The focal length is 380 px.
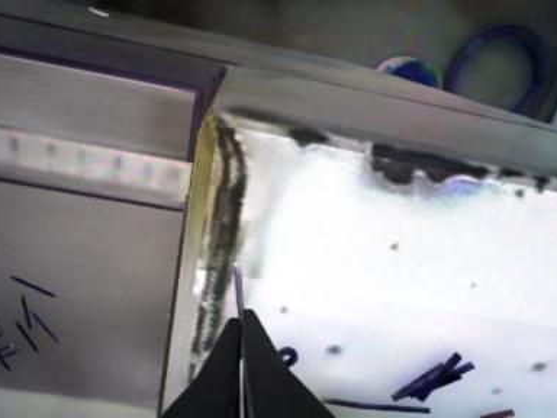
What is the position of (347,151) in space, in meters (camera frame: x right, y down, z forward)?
(0.017, -0.014, 0.096)

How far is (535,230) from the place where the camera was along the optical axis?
111mm

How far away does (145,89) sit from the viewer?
0.105m

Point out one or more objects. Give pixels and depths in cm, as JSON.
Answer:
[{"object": "dark blue wire offcut", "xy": [450, 360], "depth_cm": 12.7}, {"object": "blue coil", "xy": [535, 54], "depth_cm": 92.3}, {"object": "stray dark wire", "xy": [411, 408], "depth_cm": 13.7}]

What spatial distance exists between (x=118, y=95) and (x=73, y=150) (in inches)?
0.90

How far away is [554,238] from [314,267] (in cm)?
6.8

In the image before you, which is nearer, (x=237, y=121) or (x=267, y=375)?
(x=267, y=375)

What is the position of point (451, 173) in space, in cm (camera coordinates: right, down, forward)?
(4.5, -0.9, 10.1)

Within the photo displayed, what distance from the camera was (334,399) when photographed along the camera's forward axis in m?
0.133

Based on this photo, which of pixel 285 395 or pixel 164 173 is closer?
pixel 285 395

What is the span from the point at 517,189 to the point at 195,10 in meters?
0.891

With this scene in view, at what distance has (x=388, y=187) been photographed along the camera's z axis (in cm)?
10.2

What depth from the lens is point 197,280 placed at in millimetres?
110

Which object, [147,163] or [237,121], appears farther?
[147,163]

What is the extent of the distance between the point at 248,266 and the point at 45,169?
70 mm

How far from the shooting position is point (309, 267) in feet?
0.363

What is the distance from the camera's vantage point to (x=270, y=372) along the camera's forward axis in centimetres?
7.0

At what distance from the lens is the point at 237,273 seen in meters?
0.098
